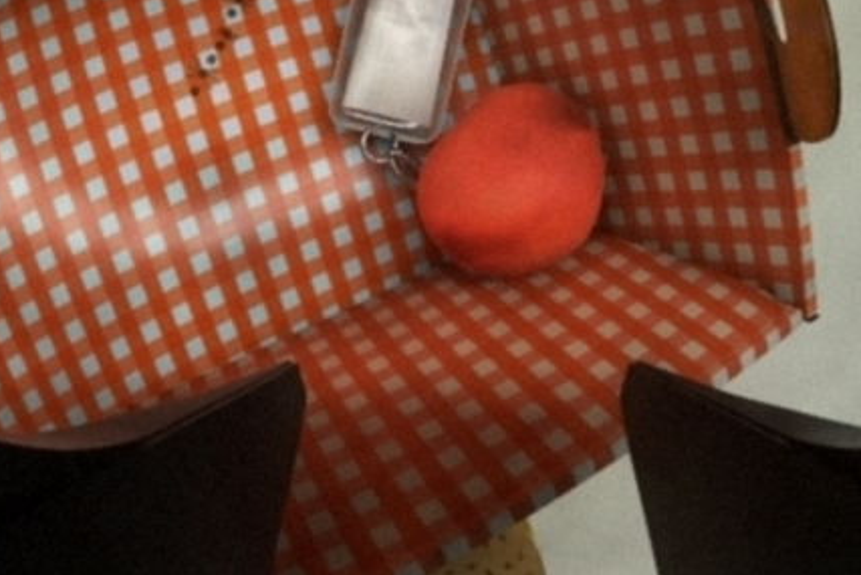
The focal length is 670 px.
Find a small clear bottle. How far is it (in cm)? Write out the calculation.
Location: (426, 3)
Opposite edges: (342, 32), (457, 59)
Size in the image = sqrt((457 - 342)**2 + (59 - 32)**2) = 118 px
Actual size ~ 3.4 cm
Depth = focal length * actual size / size in the image = 670 * 3.4 / 118 = 19.3 cm
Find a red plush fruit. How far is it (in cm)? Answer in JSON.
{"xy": [482, 192], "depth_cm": 15.9}
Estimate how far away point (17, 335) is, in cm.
15.9
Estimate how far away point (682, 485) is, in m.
0.097
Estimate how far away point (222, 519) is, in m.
0.086
